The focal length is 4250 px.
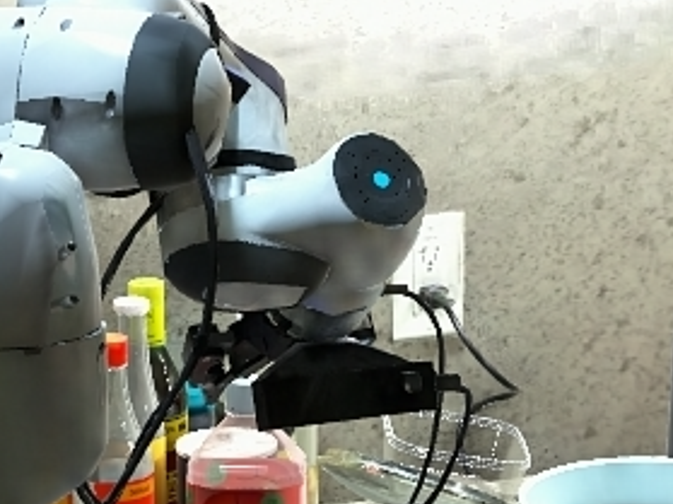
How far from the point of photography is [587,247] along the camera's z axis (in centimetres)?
392.2

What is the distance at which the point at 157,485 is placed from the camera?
3.598m

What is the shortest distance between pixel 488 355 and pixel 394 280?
12.9 cm

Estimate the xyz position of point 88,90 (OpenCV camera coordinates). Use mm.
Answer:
(-145, -94, 2480)

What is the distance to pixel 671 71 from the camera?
391.6 centimetres

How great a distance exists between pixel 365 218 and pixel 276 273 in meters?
0.073

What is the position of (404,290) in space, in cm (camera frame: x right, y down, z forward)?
(4.9, 2.8, 305.8)

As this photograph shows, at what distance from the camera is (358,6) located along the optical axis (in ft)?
12.353

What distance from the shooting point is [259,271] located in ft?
9.415

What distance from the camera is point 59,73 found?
248.6 cm

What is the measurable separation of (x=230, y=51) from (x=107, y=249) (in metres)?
0.855

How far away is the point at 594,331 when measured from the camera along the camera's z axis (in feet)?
12.947

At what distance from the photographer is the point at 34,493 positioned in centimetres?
245.5

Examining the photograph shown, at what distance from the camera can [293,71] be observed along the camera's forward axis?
12.314 feet

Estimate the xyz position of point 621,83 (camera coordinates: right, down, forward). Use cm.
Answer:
(26.1, -15.5, 389.6)
